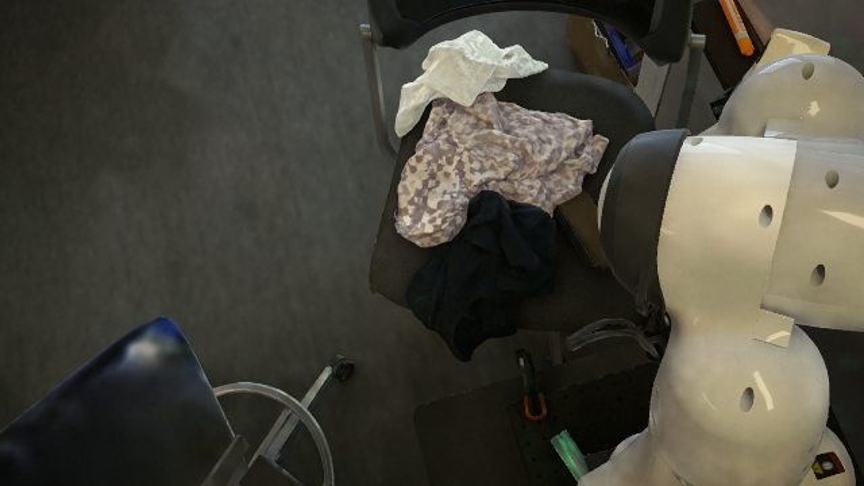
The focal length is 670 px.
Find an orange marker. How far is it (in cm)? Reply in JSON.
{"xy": [739, 34], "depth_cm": 105.1}
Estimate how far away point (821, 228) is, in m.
0.363
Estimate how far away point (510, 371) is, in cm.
184.9
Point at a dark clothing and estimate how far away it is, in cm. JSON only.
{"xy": [459, 297], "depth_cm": 113.8}
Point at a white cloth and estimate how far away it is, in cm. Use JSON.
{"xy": [482, 60], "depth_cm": 120.4}
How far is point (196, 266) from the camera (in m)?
2.115
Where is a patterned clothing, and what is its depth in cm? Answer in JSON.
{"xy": [547, 166], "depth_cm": 116.6}
